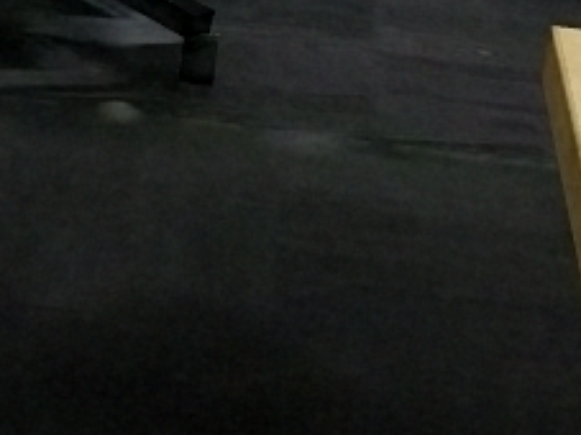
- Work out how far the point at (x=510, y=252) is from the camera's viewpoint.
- 2.67 m
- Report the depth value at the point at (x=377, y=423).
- 2.30 m
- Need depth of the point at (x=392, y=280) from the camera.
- 2.57 m
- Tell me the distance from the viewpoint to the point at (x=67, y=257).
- 2.53 m
